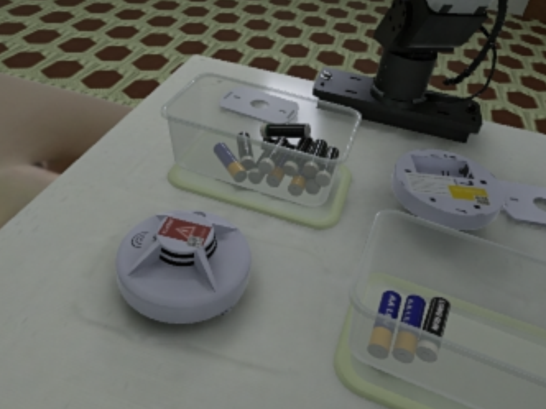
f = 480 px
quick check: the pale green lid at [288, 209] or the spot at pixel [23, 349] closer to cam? The spot at pixel [23, 349]
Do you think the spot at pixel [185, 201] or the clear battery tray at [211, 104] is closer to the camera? The spot at pixel [185, 201]
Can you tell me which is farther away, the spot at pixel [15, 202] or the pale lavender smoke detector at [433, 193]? The spot at pixel [15, 202]
